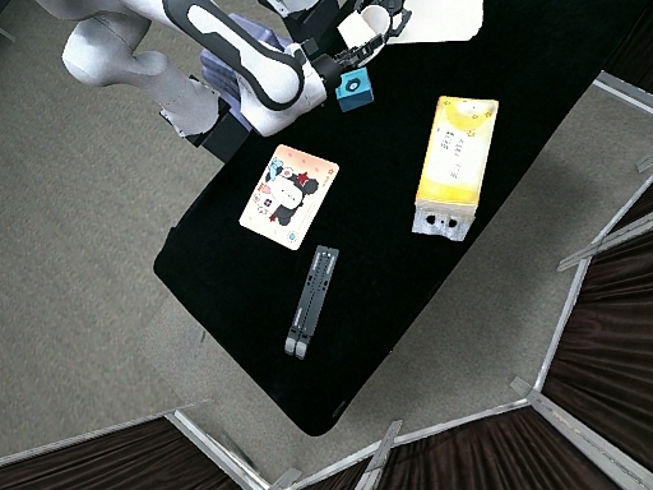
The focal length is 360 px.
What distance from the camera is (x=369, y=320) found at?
0.844m

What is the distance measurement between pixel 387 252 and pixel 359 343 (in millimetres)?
229

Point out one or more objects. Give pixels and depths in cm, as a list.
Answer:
- yellow tissue pack (462, 121): 80.2 cm
- white mouse (285, 189): 96.1 cm
- cartoon mousepad (295, 161): 100.5 cm
- black folded laptop stand (325, 263): 89.6 cm
- small blue box (359, 96): 93.8 cm

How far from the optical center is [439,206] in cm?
79.2

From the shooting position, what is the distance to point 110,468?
1.040 metres

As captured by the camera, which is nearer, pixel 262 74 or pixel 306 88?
pixel 262 74

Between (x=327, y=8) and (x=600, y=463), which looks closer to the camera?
(x=600, y=463)

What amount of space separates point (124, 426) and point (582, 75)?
1697 mm

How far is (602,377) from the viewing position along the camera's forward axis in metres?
0.764

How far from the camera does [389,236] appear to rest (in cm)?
87.5

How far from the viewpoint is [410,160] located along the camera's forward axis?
0.905 m

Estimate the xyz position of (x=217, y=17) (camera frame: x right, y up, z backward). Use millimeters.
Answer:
(-169, 353, -552)

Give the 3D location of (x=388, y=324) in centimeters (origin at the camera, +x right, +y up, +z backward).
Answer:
(14.4, -18.6, -82.9)

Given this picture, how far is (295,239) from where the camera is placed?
94.9 centimetres

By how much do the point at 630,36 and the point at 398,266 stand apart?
3.291 feet

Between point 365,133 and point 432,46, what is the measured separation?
11.64 inches

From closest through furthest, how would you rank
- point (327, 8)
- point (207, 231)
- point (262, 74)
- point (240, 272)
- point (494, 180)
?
point (262, 74) < point (494, 180) < point (240, 272) < point (207, 231) < point (327, 8)

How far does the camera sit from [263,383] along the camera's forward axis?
0.888m
